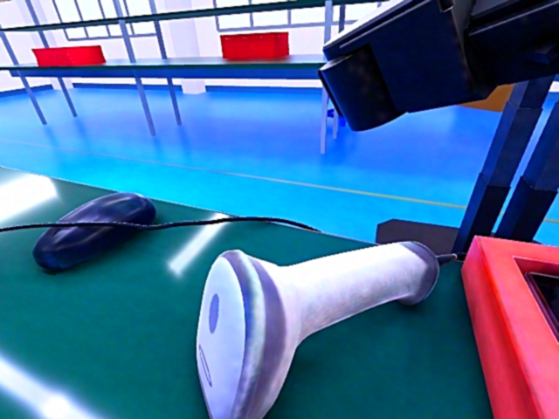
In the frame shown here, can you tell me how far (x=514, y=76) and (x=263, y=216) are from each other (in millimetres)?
1530

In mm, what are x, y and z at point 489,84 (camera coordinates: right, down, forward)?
(185, -110, 248)

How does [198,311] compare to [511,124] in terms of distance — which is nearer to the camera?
[198,311]

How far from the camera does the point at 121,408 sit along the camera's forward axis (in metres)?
0.160

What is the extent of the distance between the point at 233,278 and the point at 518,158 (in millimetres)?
804

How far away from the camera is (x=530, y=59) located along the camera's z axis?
20.6 cm

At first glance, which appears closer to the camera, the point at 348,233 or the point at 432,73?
the point at 432,73

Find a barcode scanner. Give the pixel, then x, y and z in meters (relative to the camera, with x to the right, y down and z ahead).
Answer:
(271, 321), at (-0.003, 0.046, 0.117)

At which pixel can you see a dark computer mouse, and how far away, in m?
(50,257), 0.250 m

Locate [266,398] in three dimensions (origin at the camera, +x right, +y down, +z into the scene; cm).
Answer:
(-0.6, 8.7, 12.9)

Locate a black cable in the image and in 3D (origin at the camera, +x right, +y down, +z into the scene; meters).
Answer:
(127, 226), at (-0.141, 0.016, 0.261)

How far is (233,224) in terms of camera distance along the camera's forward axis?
0.312 meters

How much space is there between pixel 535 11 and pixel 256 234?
0.270 meters

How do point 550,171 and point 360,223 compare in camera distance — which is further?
point 360,223

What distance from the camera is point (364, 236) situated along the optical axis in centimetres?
151.3

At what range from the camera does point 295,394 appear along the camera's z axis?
0.162 metres

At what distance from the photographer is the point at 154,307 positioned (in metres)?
0.220

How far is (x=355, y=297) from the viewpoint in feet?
0.500

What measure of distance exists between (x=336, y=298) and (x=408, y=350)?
78 mm

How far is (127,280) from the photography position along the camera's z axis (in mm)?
246
